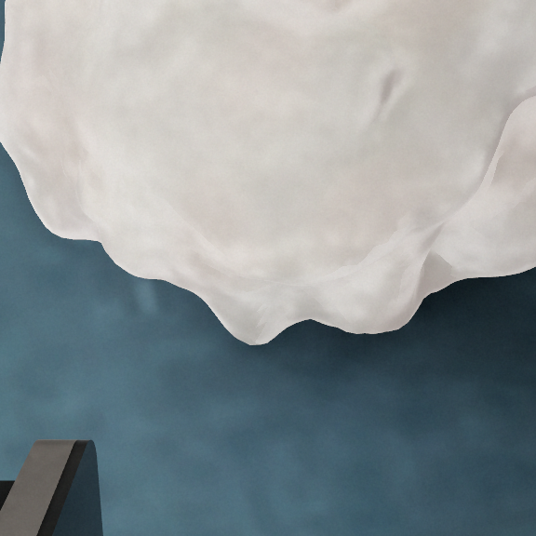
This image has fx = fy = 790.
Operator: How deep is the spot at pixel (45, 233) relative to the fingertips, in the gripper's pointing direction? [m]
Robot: 0.101
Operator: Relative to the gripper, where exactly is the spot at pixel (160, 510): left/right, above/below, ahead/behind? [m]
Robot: left: 0.036 / down: 0.061 / forward: 0.079
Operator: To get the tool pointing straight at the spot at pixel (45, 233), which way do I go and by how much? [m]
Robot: left: 0.065 / up: 0.005
